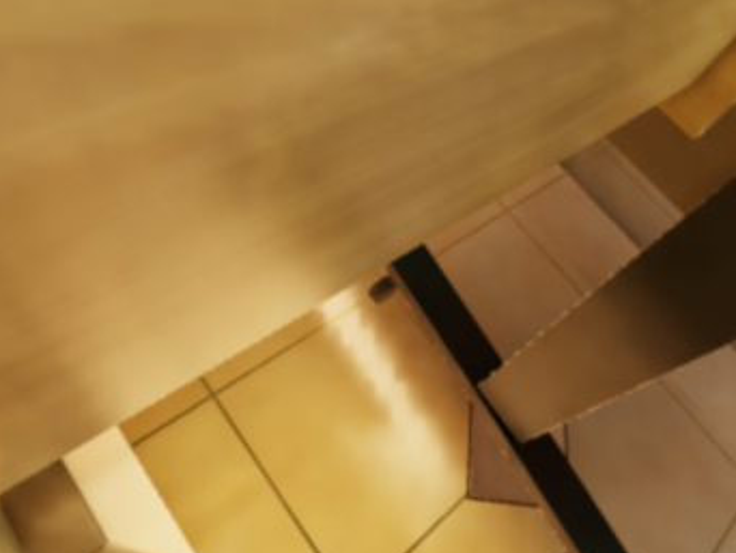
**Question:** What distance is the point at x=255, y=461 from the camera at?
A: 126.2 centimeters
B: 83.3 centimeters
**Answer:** B

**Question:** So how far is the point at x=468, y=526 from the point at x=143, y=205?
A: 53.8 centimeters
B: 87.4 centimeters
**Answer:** B

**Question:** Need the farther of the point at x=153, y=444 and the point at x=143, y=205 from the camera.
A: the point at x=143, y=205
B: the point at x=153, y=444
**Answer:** B

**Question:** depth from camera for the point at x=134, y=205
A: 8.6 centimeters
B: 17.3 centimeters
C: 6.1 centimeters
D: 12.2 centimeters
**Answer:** A

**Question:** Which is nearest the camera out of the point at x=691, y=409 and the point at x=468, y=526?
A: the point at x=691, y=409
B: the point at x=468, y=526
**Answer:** B

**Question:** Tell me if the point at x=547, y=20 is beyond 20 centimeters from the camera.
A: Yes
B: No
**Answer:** B

